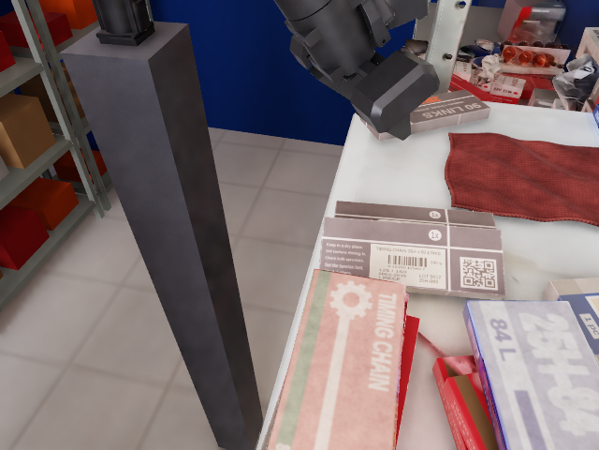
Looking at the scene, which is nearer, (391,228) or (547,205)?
(391,228)

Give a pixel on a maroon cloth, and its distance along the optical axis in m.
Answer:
[474,173], 0.412 m

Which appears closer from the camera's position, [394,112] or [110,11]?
[394,112]

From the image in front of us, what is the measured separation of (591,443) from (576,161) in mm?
298

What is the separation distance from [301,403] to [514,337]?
125mm

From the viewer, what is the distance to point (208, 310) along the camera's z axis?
104.5cm

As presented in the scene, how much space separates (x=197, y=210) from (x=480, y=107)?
559mm

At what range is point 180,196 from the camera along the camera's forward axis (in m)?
0.796

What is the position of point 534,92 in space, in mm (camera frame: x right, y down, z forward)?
(414, -233, 779)

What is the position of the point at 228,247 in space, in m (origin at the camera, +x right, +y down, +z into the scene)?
(-0.171, 0.053, 1.072)

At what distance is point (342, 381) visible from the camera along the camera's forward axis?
220 millimetres

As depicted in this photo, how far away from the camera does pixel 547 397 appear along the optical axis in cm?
22.1

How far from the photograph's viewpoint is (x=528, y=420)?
213 millimetres

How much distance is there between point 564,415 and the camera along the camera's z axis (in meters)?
0.214

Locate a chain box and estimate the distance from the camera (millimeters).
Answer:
(335, 379), 221 millimeters

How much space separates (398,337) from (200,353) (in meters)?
1.065

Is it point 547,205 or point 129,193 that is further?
point 129,193

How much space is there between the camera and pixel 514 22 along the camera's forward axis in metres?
1.110

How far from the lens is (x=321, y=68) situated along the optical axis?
39.4 centimetres
